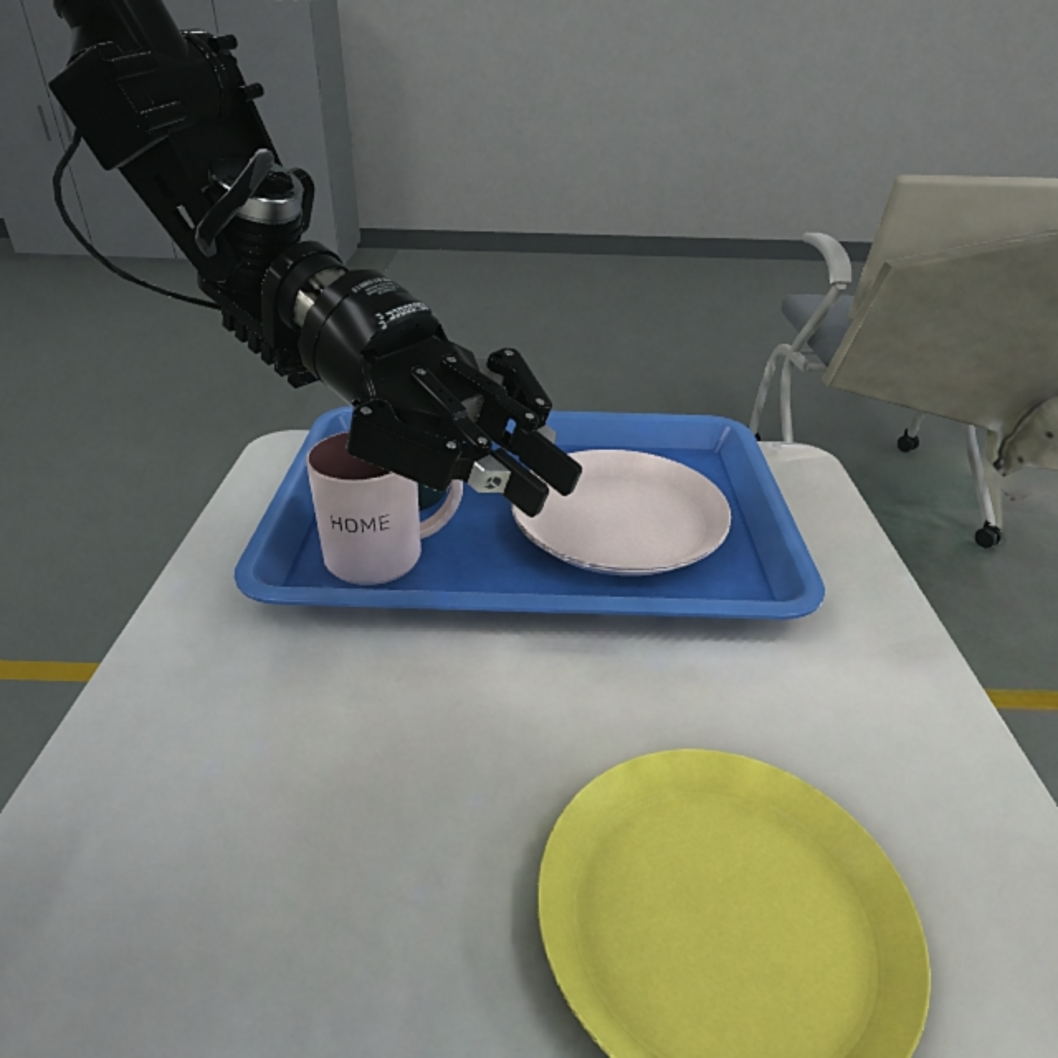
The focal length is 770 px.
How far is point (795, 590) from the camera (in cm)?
57.0
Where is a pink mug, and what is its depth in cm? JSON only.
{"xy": [377, 536], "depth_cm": 56.9}
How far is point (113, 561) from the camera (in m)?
1.838
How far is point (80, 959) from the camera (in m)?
0.365
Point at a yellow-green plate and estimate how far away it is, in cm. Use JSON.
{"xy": [739, 939], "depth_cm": 37.4}
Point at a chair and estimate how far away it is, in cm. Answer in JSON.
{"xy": [954, 248], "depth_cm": 156.1}
